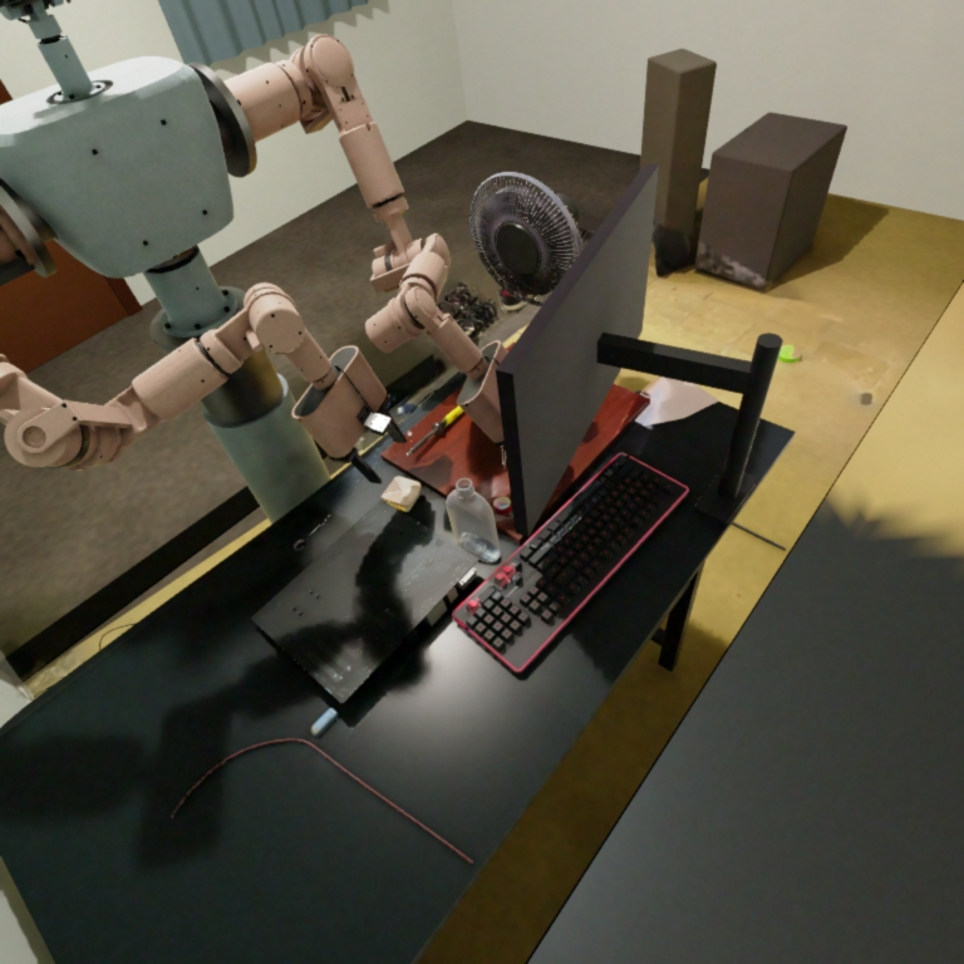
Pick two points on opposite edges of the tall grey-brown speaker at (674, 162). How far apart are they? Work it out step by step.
True span ≈ 25.2 cm
Endpoints: (640, 157), (701, 166)
Span in the image = √((701 - 640)² + (166 - 157)²) = 62 px
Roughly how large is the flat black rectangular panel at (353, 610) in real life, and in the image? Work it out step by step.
True span ≈ 29.6 cm
Endpoints: (297, 662), (438, 534)
Span in the image = √((438 - 297)² + (662 - 534)²) = 190 px
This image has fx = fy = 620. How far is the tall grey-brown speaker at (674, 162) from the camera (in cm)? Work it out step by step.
Depth = focal length × true span / span in the image = 620 × 25.2 / 62 = 252.0 cm
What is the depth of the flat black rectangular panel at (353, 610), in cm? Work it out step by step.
Depth = focal length × true span / span in the image = 620 × 29.6 / 190 = 96.6 cm
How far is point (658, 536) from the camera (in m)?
1.037
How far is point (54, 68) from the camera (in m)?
0.823
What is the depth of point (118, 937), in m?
0.757
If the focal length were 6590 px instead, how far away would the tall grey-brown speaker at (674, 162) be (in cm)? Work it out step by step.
Depth = focal length × true span / span in the image = 6590 × 25.2 / 62 = 2678.5 cm
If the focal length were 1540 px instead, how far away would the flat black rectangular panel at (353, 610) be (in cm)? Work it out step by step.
Depth = focal length × true span / span in the image = 1540 × 29.6 / 190 = 239.9 cm
